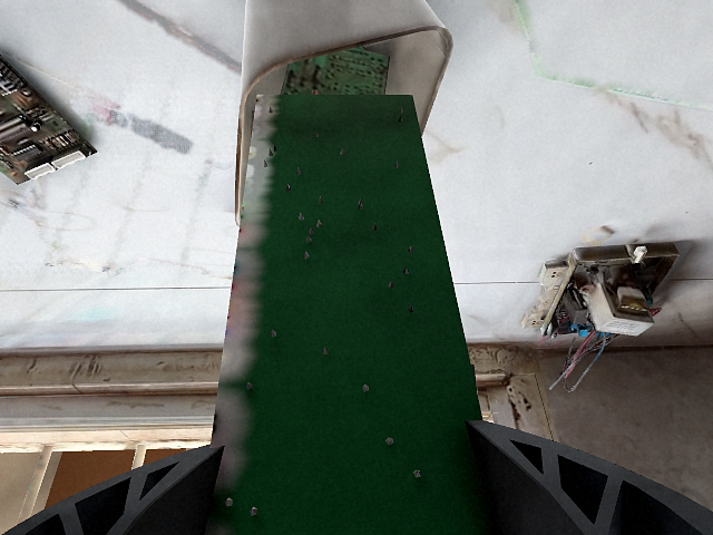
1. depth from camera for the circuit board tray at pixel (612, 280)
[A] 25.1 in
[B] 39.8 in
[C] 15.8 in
[C] 15.8 in
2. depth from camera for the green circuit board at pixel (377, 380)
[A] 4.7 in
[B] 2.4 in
[A] 4.7 in
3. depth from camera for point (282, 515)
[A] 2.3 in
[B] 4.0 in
[B] 4.0 in
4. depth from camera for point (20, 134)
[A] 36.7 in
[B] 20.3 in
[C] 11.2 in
[C] 11.2 in
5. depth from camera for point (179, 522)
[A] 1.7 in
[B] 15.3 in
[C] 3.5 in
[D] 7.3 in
[C] 3.5 in
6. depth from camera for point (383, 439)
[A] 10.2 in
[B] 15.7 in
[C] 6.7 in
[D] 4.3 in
[D] 4.3 in
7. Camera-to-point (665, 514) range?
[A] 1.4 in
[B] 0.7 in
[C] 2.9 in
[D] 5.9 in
[C] 2.9 in
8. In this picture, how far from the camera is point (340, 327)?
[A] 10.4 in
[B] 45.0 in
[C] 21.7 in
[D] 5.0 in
[D] 5.0 in
